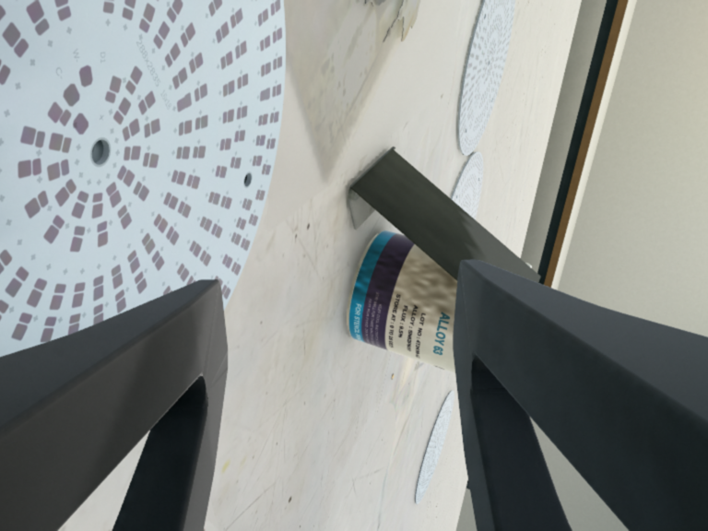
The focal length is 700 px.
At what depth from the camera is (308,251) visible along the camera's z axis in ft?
0.878

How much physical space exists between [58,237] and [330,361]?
0.230 meters

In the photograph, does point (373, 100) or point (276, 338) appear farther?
point (373, 100)

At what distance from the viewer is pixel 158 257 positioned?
0.452 ft

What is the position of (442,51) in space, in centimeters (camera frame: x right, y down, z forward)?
(4.6, -11.3, 36.7)

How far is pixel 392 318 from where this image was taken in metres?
0.322

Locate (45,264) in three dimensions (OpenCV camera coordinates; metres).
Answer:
(-0.048, 0.000, 0.109)

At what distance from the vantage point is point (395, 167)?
31.4 centimetres

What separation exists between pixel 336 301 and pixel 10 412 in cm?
27.4

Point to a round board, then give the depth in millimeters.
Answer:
(488, 63), 474 millimeters

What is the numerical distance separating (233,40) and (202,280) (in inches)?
2.70

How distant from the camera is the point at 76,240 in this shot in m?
0.115

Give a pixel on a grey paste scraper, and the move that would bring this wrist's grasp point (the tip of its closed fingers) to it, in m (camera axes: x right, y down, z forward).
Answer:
(455, 238), offset (0.046, -0.018, 0.201)

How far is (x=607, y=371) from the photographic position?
0.045 metres

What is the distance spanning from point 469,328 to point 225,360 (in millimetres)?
36

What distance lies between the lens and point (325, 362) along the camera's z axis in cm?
32.6

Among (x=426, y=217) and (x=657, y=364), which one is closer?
(x=657, y=364)

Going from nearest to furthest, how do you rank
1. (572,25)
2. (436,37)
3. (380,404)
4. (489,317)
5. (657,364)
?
(657,364), (489,317), (436,37), (380,404), (572,25)

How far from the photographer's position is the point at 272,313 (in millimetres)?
252
